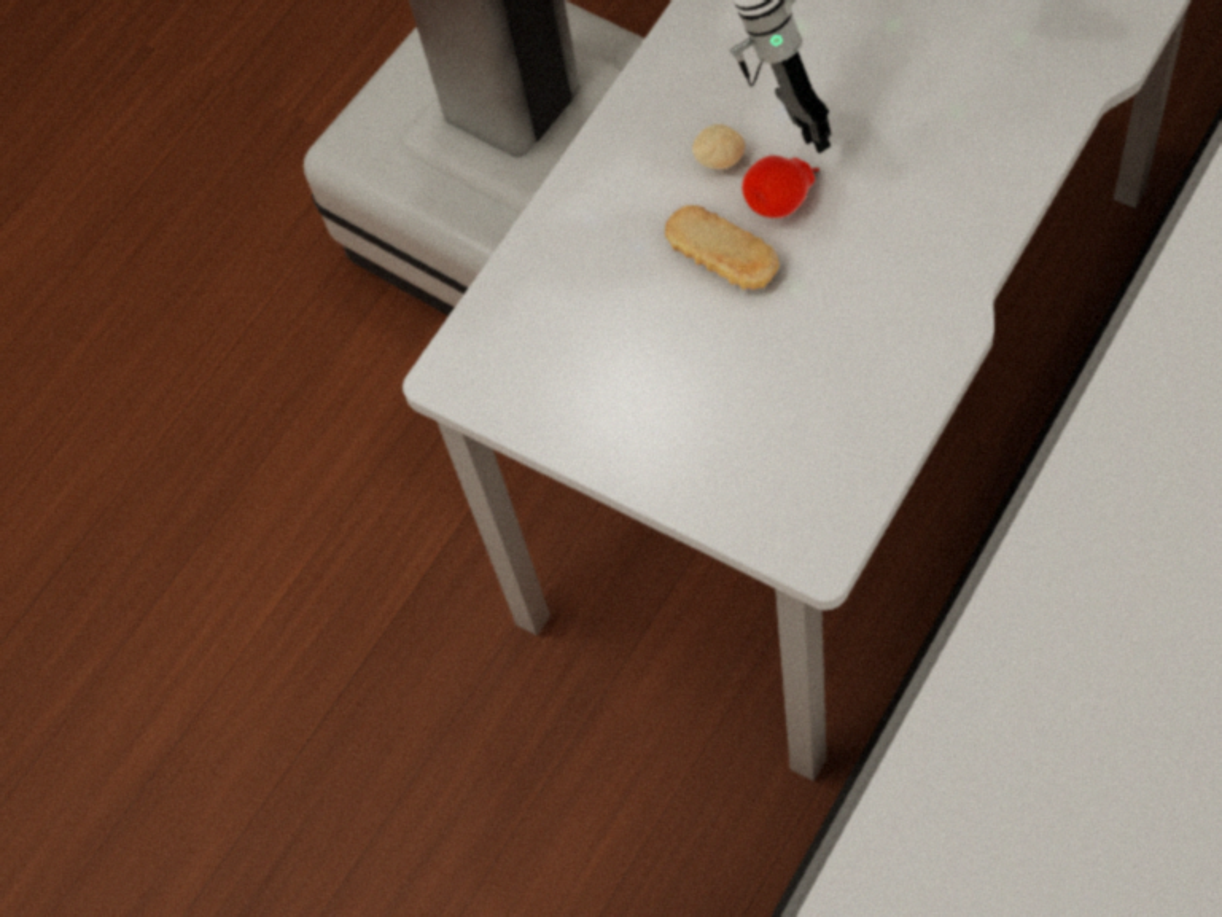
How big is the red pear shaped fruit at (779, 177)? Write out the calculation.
Actual size ≈ 8.1 cm
Edges: (762, 215), (789, 157)
Size in the image = √((789 − 762)² + (215 − 157)²) = 64 px
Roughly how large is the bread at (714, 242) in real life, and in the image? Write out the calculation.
Actual size ≈ 15.2 cm
Edges: (669, 217), (773, 276)
Size in the image = √((773 − 669)² + (276 − 217)²) = 120 px
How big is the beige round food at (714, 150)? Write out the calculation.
Actual size ≈ 5.9 cm
Edges: (701, 164), (735, 130)
Size in the image = √((735 − 701)² + (164 − 130)²) = 48 px
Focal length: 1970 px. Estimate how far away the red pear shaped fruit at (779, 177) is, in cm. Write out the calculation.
Distance from the camera = focal length × actual size ÷ size in the image = 1970 × 8.1 ÷ 64 = 249.3 cm
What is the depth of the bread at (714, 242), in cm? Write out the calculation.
Distance from the camera = focal length × actual size ÷ size in the image = 1970 × 15.2 ÷ 120 = 249.5 cm
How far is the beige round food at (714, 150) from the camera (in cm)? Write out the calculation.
Distance from the camera = focal length × actual size ÷ size in the image = 1970 × 5.9 ÷ 48 = 242.1 cm
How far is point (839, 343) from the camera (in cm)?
233.8
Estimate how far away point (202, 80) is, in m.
3.59
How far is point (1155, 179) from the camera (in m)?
3.27
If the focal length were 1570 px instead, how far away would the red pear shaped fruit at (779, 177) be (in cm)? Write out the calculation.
Distance from the camera = focal length × actual size ÷ size in the image = 1570 × 8.1 ÷ 64 = 198.7 cm
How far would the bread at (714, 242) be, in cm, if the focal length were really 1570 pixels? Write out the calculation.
Distance from the camera = focal length × actual size ÷ size in the image = 1570 × 15.2 ÷ 120 = 198.9 cm
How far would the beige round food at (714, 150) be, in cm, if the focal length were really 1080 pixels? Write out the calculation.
Distance from the camera = focal length × actual size ÷ size in the image = 1080 × 5.9 ÷ 48 = 132.8 cm
